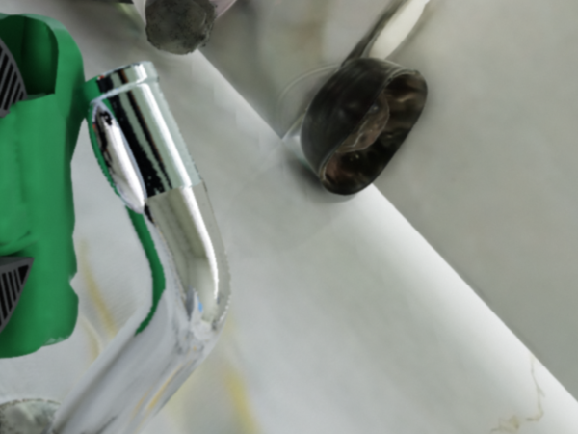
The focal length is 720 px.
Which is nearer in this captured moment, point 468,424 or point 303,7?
point 468,424

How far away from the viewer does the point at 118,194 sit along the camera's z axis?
0.194m

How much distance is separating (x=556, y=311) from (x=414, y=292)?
122 mm

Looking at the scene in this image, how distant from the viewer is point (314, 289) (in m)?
0.460

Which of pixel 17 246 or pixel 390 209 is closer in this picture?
pixel 17 246

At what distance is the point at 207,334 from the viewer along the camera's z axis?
0.682 feet

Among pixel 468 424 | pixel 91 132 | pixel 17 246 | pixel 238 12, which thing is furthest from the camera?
pixel 238 12

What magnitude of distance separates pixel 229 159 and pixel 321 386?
18.5cm

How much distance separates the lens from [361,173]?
1.949ft

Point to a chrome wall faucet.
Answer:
(174, 260)

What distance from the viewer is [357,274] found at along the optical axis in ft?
1.656

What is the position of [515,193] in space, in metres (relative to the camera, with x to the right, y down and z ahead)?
(0.178, -0.018, 0.564)

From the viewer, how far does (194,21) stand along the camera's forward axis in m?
0.497

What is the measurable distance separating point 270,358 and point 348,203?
0.211 metres

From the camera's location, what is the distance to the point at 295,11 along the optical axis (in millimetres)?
554

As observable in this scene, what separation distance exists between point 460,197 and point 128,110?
1.419ft

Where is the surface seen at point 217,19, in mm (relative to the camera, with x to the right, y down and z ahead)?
(-59, -162, 592)

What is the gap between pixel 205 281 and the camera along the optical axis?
0.202 metres

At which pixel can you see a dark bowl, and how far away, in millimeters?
(376, 122), 552 millimeters

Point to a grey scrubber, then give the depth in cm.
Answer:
(168,20), 48.8 cm
